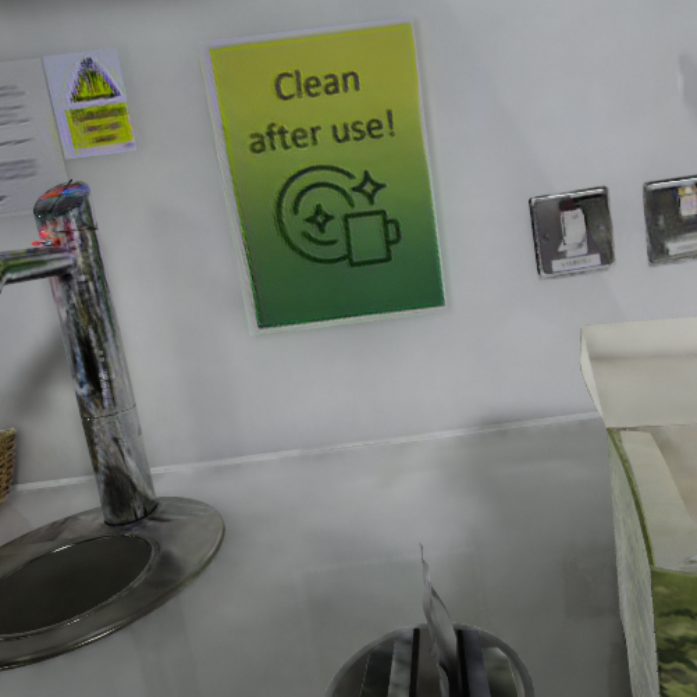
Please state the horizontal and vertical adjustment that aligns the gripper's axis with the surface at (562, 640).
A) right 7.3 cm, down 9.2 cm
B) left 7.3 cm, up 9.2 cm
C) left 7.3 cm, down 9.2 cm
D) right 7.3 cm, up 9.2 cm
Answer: A
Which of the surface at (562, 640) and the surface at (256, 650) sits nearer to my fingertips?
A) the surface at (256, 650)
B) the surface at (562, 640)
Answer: B
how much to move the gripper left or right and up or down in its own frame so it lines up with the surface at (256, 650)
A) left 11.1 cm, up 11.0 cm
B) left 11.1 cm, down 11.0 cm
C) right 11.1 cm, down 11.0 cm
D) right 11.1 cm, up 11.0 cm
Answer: B
